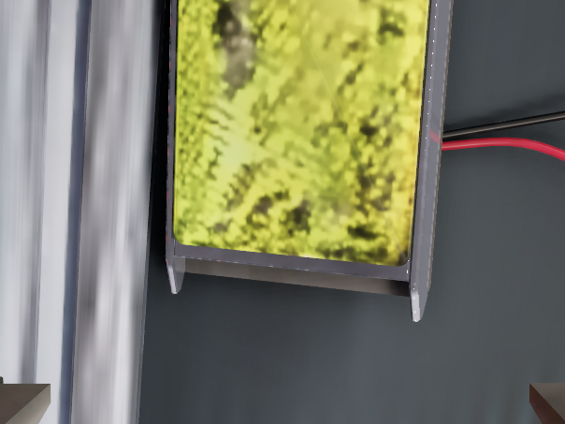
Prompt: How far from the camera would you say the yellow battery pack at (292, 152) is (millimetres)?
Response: About 171 mm

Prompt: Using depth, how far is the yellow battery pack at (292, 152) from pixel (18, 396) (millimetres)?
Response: About 74 mm

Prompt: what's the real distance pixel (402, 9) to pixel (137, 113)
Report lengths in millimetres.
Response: About 63 mm

